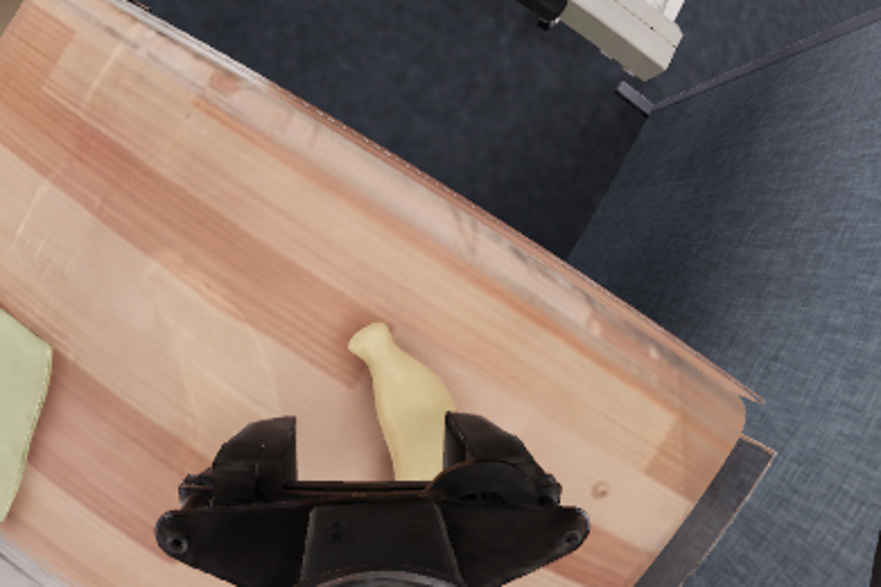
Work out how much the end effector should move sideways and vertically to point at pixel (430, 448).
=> Right by 0.9 inches / down by 0.3 inches.
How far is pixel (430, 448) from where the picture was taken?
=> Roughly 7.7 inches.
